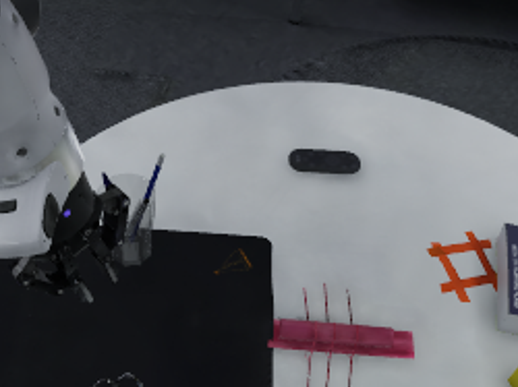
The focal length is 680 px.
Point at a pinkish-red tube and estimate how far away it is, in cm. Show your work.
Location: (400, 346)
Edges: (273, 319), (397, 357)
Size in the image = √((397 - 273)² + (357 - 319)²) = 130 px
Physical size ≈ 17.6 cm
Distance = focal length × physical size / size in the image = 680 × 17.6 / 130 = 92.1 cm
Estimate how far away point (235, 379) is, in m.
0.855
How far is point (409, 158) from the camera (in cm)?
113.9
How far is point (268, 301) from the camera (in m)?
0.932
